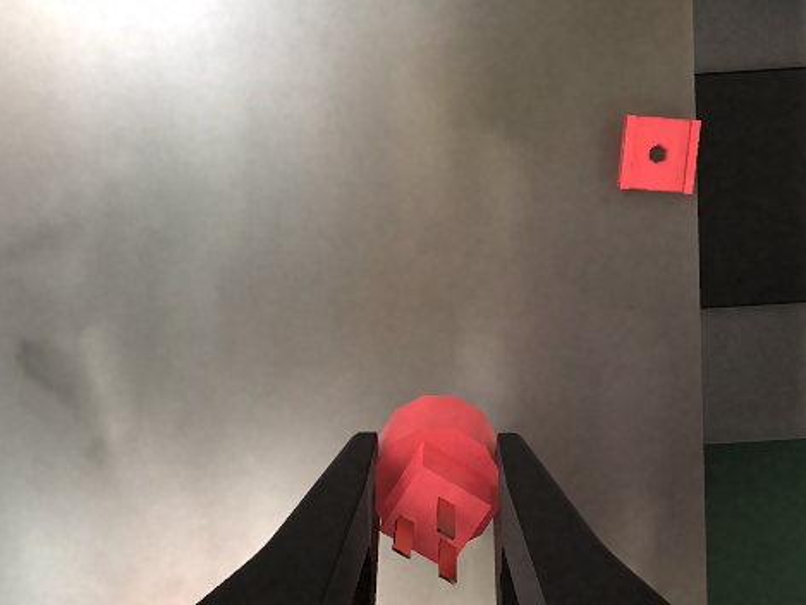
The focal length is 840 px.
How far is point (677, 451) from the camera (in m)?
0.17
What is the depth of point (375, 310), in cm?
16.5
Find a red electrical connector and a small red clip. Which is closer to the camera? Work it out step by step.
Red electrical connector: pixel (416, 459), depth ≈ 10.5 cm
Small red clip: pixel (659, 129), depth ≈ 15.7 cm
Compare the depths: 10.5 < 15.7
Answer: red electrical connector
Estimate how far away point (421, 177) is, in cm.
16.1
